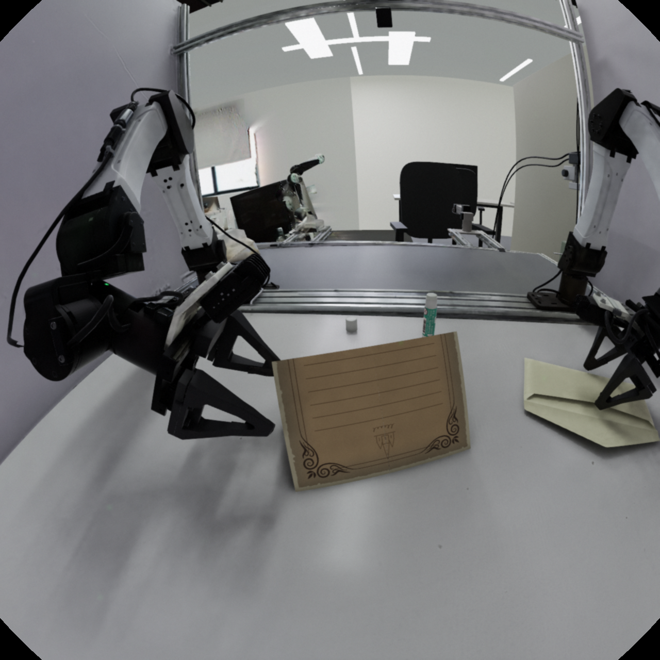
Let me check the distance from the cream envelope near (551, 392) to the tan letter near (337, 428). (Unit: cm)
28.8 cm.

Could you work out the distance between the spot at (526, 543) and the spot at (431, 258)? (Unit: cm)
82.4 cm.

Please report the distance between the lens and the tan letter near (337, 428). (Unit: cm)
26.1 cm.

does the spot at (431, 258) sit further than 200 cm away from the lens
Return a boolean.
False

What's the z-distance of the spot at (142, 407) from the camera? (Unit: cm)
35.7 cm.

